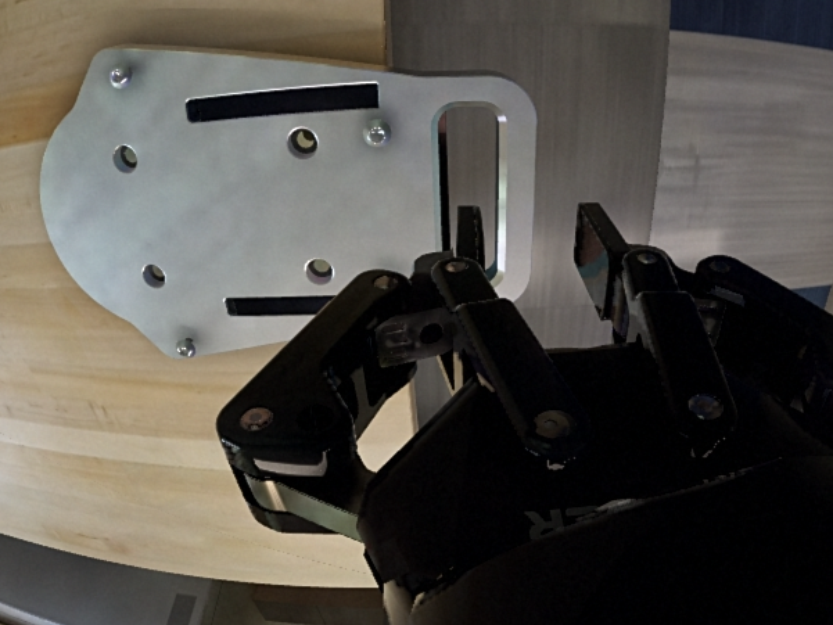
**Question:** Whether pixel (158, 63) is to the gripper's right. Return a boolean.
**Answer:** False

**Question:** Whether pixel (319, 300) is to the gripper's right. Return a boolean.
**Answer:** False

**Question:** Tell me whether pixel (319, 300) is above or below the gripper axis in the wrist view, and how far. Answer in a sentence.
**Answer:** Measured in the wrist cam image, pixel (319, 300)'s vertical distance from the end effector's aim line is 8.1 cm down.

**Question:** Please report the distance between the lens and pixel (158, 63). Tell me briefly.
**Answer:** Pixel (158, 63) has a depth from the camera of 22.7 cm.

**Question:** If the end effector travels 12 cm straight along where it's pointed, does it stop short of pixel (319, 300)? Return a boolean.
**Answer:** False

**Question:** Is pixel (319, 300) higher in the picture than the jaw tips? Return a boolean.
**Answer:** False.

